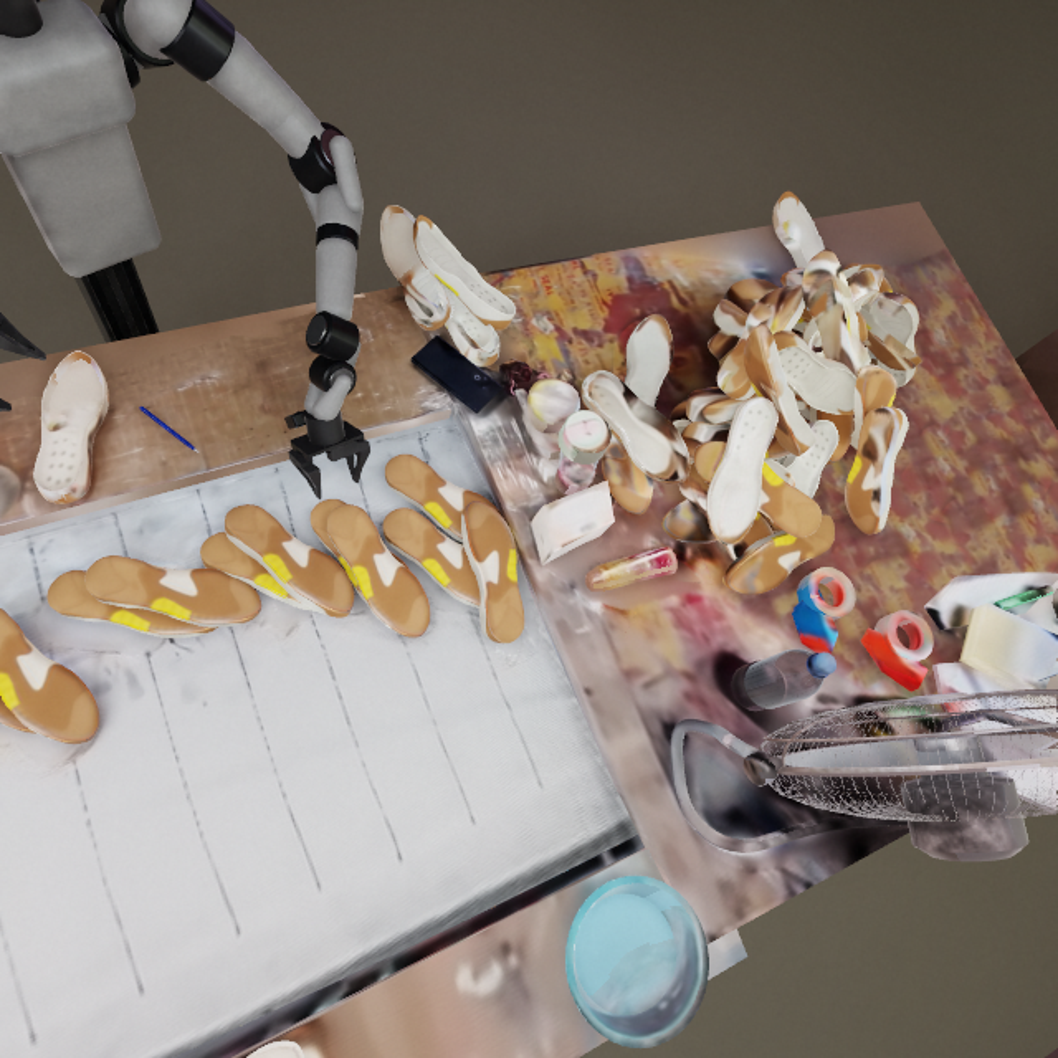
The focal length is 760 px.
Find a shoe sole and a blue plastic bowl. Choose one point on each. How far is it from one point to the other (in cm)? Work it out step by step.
Shoe sole: at (381, 571), depth ≈ 132.6 cm
Blue plastic bowl: at (658, 957), depth ≈ 122.6 cm
Offset in the image plane ≈ 77.5 cm
Depth offset = 132.6 - 122.6 = 10.0 cm
Total distance = √(offset in the image plane² + depth offset²) = √(77.5² + 10.0²) = 78.1 cm
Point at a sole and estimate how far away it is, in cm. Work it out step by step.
Location: (200, 599)
Edges: (169, 616), (176, 569)
Size in the image = √((176 - 169)² + (616 - 569)²) = 48 px
Actual size ≈ 8.0 cm
Distance = focal length × actual size / size in the image = 760 × 8.0 / 48 = 126.7 cm
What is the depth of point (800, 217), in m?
1.836
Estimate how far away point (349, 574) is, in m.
1.333
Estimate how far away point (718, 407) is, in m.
1.431
